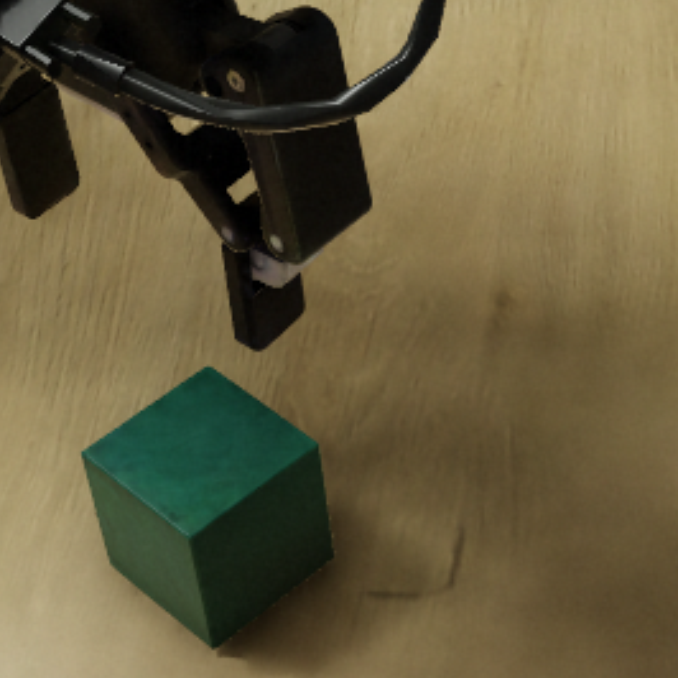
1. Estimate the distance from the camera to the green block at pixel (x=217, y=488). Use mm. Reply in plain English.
586 millimetres, roughly.
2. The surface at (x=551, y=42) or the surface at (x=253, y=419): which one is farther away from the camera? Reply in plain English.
Farther: the surface at (x=551, y=42)
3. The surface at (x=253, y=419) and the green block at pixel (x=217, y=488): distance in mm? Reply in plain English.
Around 28 millimetres, point to point.
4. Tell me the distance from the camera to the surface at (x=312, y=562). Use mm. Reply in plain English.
The depth is 621 millimetres.
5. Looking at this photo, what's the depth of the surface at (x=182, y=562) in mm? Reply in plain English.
I'd say 586 millimetres.
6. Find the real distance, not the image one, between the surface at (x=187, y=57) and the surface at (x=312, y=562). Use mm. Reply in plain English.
They're about 182 millimetres apart.
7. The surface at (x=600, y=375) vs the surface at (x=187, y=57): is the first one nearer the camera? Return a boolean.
false
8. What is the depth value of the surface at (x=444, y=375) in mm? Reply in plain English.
About 685 millimetres.
